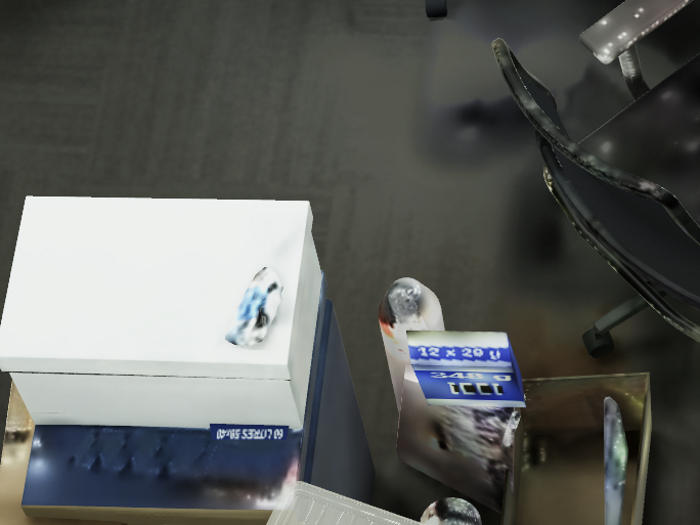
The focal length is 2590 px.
please estimate depth for point (x=658, y=424)
(Unit: centimetres) Tell me briefly. The image puts point (x=658, y=424) at a depth of 528 cm.
Is the separation between point (x=119, y=193) and the camera under 900 cm? yes
Quick one: the white cardboard box near (x=85, y=405) or point (x=567, y=409), which is farther out from the camera? Use a full sentence. For point (x=567, y=409) versus the white cardboard box near (x=85, y=405), the deeper object is point (x=567, y=409).
Assess if the blue pack near (x=490, y=372) is at a larger distance from the camera than point (x=346, y=168). no
